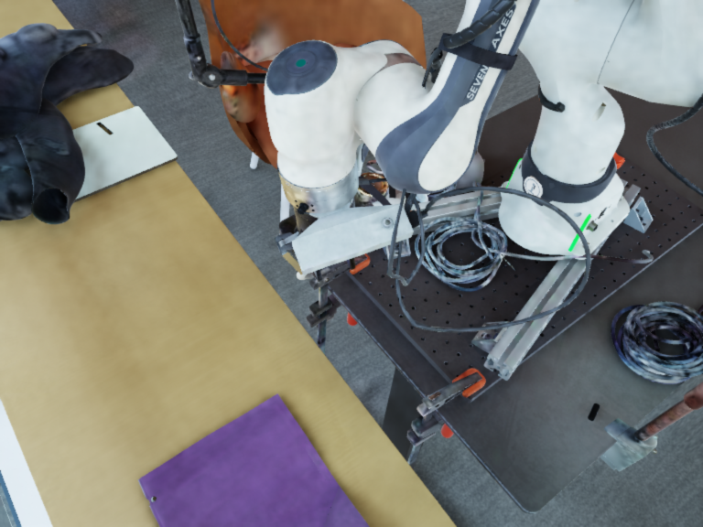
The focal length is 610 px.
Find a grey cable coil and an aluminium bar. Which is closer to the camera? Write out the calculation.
Grey cable coil: pixel (487, 268), depth ≈ 99.2 cm
Aluminium bar: pixel (502, 351), depth ≈ 86.3 cm
Compare the depths: 86.3 < 99.2
Closer: aluminium bar
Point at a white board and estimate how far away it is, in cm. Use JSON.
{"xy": [120, 150], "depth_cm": 129.3}
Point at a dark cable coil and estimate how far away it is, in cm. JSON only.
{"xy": [643, 363], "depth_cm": 90.1}
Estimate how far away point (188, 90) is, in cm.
259.6
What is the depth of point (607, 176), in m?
0.876
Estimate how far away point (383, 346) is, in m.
0.922
